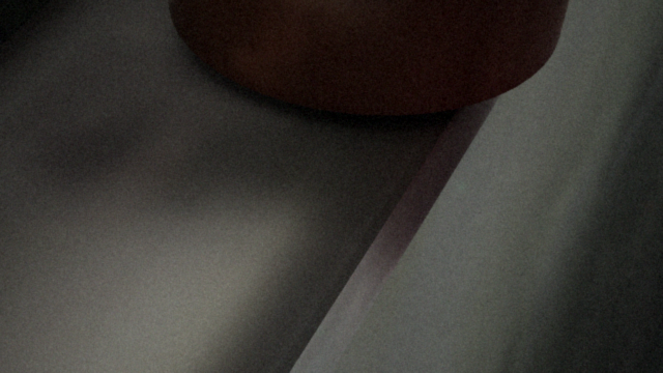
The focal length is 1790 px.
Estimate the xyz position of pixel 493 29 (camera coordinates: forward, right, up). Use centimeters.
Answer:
(42.6, 3.9, 3.7)

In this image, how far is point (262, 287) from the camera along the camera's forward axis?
0.386 meters

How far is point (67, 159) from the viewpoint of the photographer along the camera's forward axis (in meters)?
0.419

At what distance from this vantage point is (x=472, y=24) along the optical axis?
42.2cm

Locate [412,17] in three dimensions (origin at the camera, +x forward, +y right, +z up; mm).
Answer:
(415, 19, 39)

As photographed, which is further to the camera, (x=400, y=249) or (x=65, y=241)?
(x=400, y=249)

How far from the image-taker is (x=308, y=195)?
414 millimetres

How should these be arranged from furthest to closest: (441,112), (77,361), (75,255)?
(441,112) → (75,255) → (77,361)

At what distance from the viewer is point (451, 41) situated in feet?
1.387

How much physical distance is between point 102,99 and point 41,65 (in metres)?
0.022

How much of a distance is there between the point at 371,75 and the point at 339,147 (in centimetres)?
1.9

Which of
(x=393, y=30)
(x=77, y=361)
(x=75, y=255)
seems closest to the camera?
(x=77, y=361)

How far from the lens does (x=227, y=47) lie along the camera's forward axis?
437 mm

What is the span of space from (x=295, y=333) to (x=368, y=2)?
0.273ft

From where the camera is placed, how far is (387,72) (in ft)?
1.394

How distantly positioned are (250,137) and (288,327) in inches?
2.74

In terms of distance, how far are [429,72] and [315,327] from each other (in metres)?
0.080

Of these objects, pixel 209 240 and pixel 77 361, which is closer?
pixel 77 361

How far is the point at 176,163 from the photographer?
0.421 metres

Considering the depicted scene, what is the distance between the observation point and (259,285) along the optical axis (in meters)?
0.387

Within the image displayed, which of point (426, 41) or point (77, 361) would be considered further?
point (426, 41)

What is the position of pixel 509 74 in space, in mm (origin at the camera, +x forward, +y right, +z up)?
(441, 44, 28)

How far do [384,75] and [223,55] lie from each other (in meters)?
0.042
